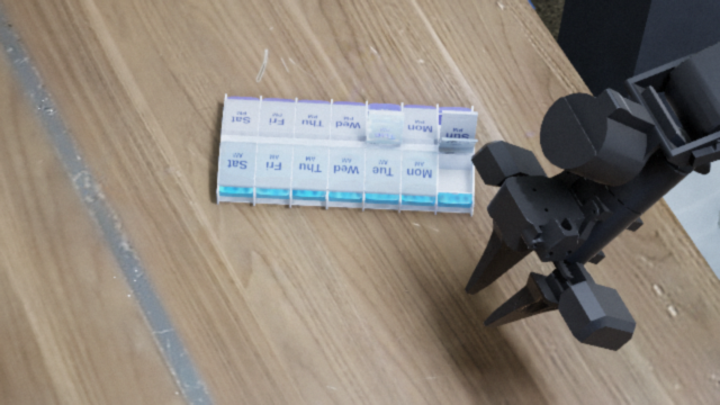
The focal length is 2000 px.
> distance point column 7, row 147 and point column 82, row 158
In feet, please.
Around 0.2 feet, point to point.
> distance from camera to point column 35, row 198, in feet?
About 5.8 feet from the camera.
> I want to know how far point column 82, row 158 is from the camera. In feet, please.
That's 5.9 feet.
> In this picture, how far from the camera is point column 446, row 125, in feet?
Estimated at 5.8 feet.
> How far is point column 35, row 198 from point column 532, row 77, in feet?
Around 1.5 feet.
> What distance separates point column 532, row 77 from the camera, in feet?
6.1 feet.
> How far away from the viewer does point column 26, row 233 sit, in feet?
The camera is 5.7 feet from point column 26, row 233.
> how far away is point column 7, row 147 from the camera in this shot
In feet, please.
5.9 feet from the camera.
